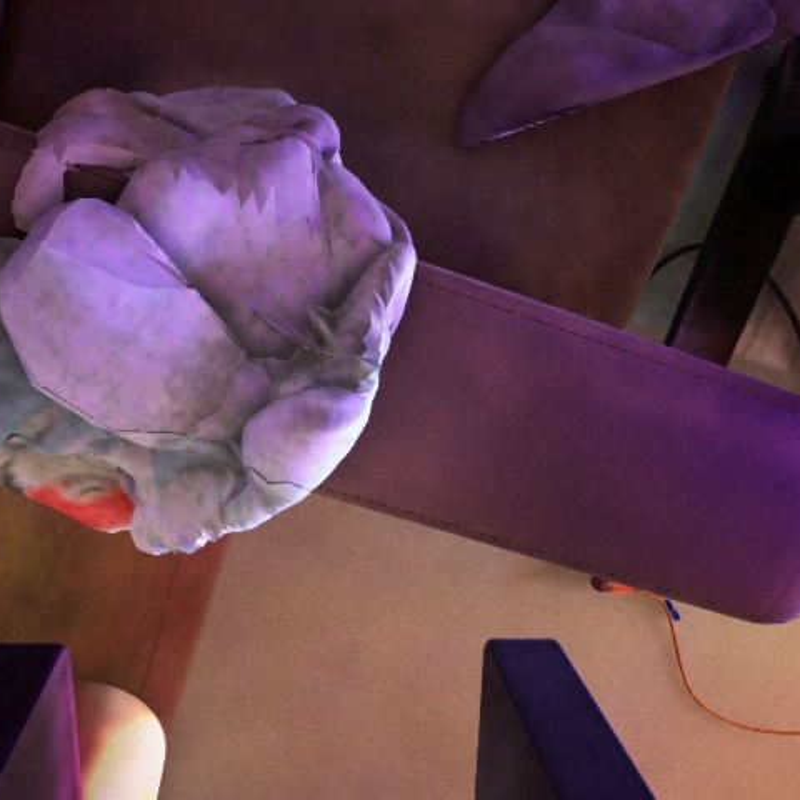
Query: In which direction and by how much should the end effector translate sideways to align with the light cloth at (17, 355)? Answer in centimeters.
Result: 9.9 centimeters left
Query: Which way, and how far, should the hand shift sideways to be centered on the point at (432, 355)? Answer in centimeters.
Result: 5.5 centimeters right
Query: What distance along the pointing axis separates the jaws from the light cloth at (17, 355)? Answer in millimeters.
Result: 192 millimeters
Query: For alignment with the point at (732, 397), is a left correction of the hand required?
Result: no
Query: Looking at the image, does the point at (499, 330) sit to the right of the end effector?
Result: yes
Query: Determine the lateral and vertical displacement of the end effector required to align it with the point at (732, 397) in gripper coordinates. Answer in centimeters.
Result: 17.8 centimeters right, then 1.6 centimeters down
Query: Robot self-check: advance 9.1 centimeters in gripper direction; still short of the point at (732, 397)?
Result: yes
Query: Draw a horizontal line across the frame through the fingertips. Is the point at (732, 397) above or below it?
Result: above
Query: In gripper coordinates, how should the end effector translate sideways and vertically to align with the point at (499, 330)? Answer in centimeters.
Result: 8.0 centimeters right, then 1.2 centimeters up
